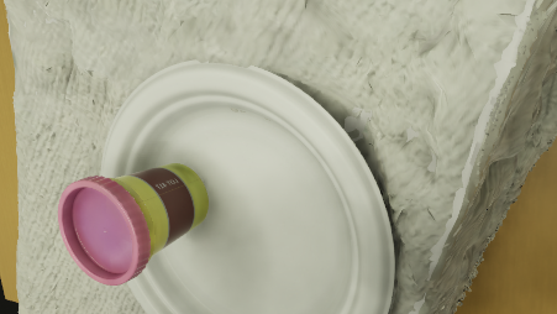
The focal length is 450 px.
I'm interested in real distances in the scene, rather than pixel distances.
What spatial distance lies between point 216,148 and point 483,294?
24.3cm

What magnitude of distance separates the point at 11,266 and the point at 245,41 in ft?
2.09

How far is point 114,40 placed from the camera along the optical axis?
24.5cm

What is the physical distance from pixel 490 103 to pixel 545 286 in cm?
22.3

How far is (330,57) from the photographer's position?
190mm

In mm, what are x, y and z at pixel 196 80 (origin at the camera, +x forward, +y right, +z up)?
(212, -36, 35)

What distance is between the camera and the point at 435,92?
0.17 meters

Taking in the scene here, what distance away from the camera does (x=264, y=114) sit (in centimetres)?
20.4

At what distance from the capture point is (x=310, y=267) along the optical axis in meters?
0.23

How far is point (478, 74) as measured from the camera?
15.9 cm

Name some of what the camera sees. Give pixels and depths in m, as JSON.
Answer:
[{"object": "play dough tub", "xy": [169, 218], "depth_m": 0.222}, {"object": "box", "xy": [506, 76], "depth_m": 0.157}]

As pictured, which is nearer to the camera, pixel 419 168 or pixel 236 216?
pixel 419 168

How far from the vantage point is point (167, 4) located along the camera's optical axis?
21.3cm

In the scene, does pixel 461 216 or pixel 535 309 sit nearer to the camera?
pixel 461 216

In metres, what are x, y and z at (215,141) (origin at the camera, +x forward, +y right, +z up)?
(0.238, -0.032, 0.008)

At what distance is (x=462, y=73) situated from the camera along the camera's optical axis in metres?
0.16

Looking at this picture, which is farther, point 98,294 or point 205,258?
point 98,294

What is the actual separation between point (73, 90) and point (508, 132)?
0.23 meters
